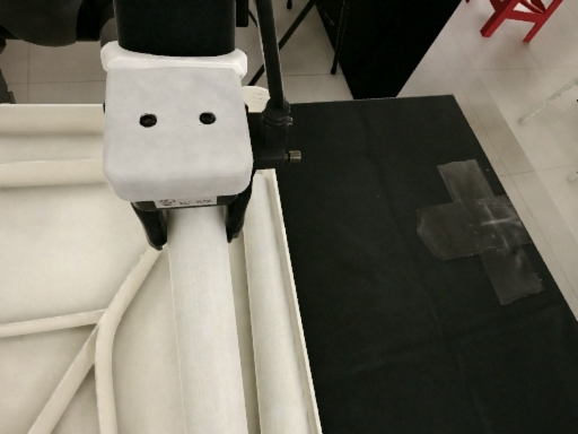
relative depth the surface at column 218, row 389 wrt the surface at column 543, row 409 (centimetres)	-12.4
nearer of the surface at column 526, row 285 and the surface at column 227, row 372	surface at column 227, row 372
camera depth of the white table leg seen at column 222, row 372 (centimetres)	18.9
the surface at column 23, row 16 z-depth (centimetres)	44.9
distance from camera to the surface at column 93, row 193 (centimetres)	30.4
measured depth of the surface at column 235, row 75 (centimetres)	13.3
